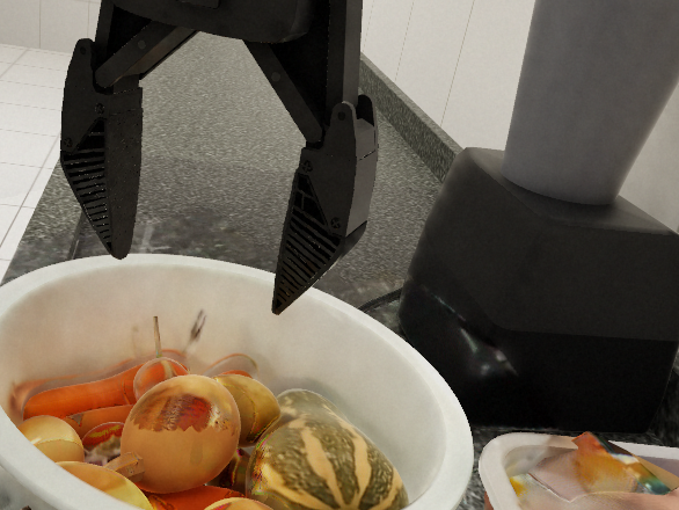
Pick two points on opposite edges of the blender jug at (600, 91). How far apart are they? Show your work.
Real span ≈ 10.0 cm
Edge pixels: (520, 74), (667, 105)
Span in pixels = √((667 − 520)² + (105 − 74)²) = 150 px
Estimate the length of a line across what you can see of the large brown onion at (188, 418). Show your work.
Real span ≈ 6.7 cm
Edge pixels: (151, 492), (210, 377)
Span in pixels = √((210 − 151)² + (492 − 377)²) = 129 px
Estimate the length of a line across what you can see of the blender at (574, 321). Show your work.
Real span ≈ 21.5 cm
Edge pixels: (411, 260), (675, 359)
Span in pixels = √((675 − 411)² + (359 − 260)²) = 282 px
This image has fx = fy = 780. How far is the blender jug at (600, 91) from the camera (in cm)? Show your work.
Depth = focal length × real span ÷ span in pixels = 780 × 10.0 ÷ 150 = 52.0 cm
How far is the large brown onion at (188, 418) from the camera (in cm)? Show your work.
Depth = focal length × real span ÷ span in pixels = 780 × 6.7 ÷ 129 = 40.5 cm
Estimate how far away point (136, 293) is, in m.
0.481
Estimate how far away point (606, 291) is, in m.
0.535
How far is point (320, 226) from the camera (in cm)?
31.1
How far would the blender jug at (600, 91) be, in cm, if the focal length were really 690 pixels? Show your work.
Depth = focal length × real span ÷ span in pixels = 690 × 10.0 ÷ 150 = 46.0 cm
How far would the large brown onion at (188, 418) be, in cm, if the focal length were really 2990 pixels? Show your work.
Depth = focal length × real span ÷ span in pixels = 2990 × 6.7 ÷ 129 = 155.3 cm
